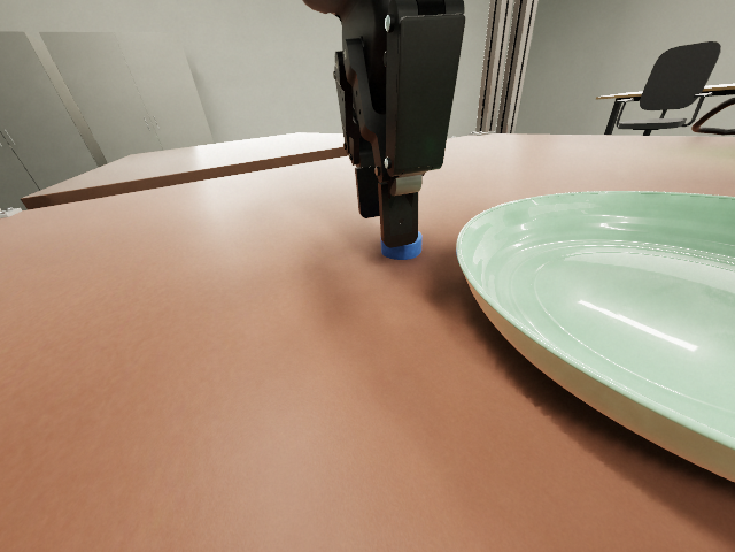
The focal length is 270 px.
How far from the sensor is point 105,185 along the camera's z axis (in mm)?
652

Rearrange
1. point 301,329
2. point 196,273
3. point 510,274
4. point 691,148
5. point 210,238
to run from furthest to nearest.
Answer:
point 691,148, point 210,238, point 196,273, point 510,274, point 301,329

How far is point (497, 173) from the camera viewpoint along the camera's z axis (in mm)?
407

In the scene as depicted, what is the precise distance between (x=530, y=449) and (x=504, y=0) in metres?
0.992

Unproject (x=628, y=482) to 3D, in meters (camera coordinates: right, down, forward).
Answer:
(0.072, 0.058, 0.079)

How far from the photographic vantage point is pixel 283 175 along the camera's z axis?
0.547 meters

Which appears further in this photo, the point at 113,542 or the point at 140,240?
the point at 140,240

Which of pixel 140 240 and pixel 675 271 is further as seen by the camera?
pixel 140 240

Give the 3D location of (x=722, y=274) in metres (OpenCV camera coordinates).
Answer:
(0.183, -0.001, 0.150)

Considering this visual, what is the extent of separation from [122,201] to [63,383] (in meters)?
0.481

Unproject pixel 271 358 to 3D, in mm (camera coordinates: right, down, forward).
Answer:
(-46, 39, 127)

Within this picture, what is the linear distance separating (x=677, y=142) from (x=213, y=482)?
0.761m

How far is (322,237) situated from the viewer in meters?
0.249

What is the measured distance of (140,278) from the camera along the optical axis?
0.206 metres

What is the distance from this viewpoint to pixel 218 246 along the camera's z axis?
250mm

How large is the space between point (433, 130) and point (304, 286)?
0.381ft

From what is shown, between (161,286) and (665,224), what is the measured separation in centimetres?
34.7

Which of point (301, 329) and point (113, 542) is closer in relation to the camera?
point (113, 542)

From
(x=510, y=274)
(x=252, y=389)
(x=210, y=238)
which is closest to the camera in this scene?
(x=252, y=389)

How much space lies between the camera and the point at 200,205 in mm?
392

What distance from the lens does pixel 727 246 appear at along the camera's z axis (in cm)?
16.9

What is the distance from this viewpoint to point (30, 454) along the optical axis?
9.4cm

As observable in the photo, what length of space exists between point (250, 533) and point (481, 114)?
3.305 ft
